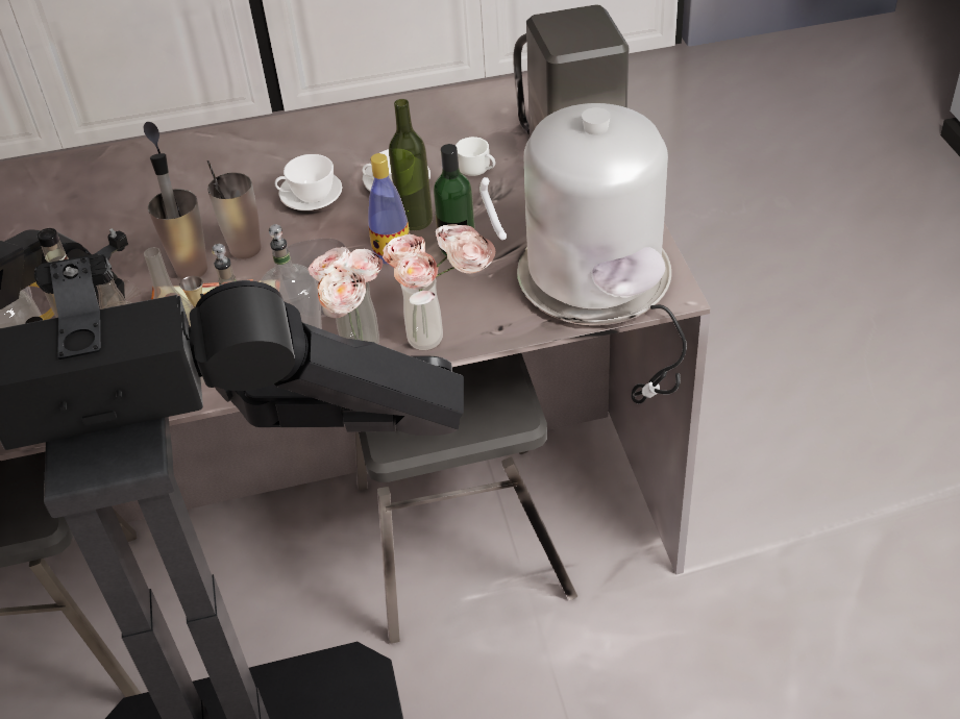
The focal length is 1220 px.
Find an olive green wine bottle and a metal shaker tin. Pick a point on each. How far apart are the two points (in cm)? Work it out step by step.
Olive green wine bottle: pixel (416, 188), depth ~ 243.9 cm
Metal shaker tin: pixel (188, 245), depth ~ 235.4 cm
Gap across the image ~ 44.8 cm
Depth gap = 243.9 - 235.4 = 8.5 cm
Total distance = sqrt(gap across the image**2 + depth gap**2) = sqrt(44.8**2 + 8.5**2) = 45.6 cm
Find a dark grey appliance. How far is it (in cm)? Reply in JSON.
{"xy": [593, 62], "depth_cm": 244.3}
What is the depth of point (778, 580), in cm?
292.5
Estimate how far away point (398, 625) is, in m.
2.799
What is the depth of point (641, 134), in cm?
215.9
